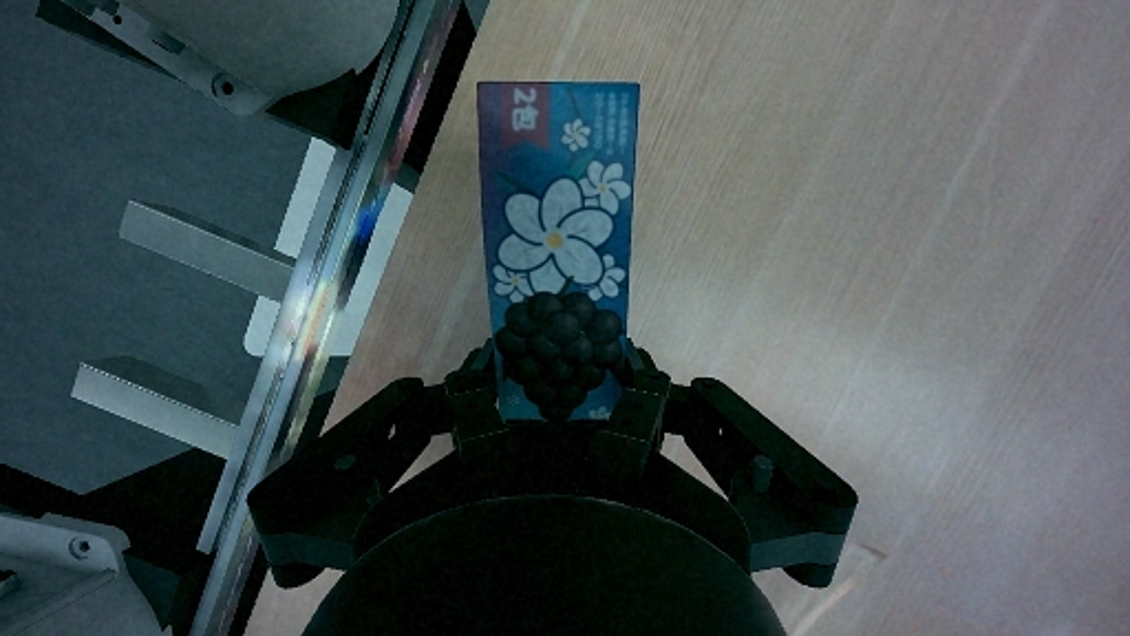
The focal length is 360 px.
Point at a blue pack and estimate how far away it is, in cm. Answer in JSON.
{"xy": [530, 135], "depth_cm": 12.2}
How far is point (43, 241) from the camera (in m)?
0.981
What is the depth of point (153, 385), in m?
0.276
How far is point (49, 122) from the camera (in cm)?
95.4
